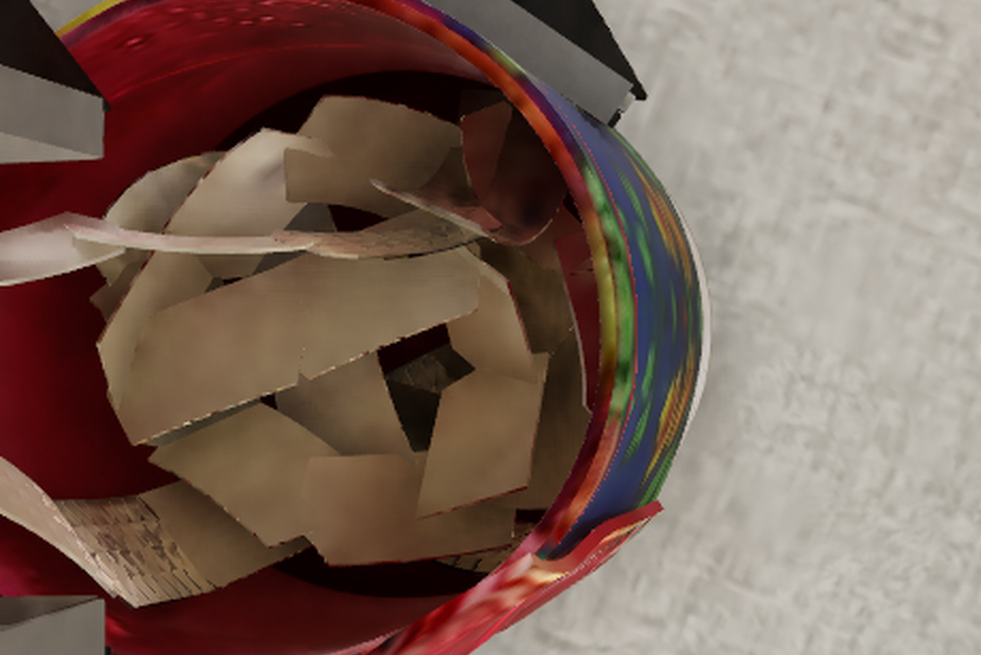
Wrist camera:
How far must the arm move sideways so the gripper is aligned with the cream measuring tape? right 0.018 m
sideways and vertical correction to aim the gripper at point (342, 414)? right 0.019 m, down 0.005 m
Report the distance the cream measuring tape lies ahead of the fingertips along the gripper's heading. 0.054 m
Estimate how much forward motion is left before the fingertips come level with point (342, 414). 0.054 m
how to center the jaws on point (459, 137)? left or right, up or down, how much right 0.035 m, up 0.031 m
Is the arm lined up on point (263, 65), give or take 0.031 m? no
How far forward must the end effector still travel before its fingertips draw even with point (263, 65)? 0.045 m
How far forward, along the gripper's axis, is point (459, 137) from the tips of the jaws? 0.053 m
